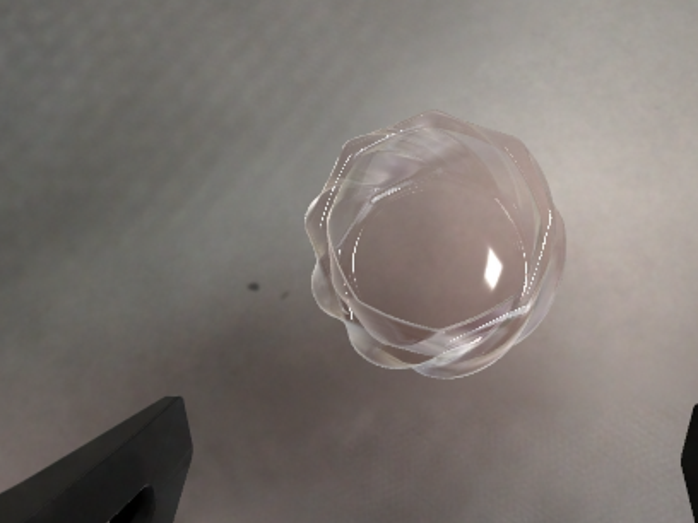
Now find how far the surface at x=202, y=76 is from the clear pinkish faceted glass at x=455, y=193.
Roughly 0.102 meters

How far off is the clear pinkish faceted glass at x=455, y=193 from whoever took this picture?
Roughly 0.196 meters

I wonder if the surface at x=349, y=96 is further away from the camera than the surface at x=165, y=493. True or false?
True

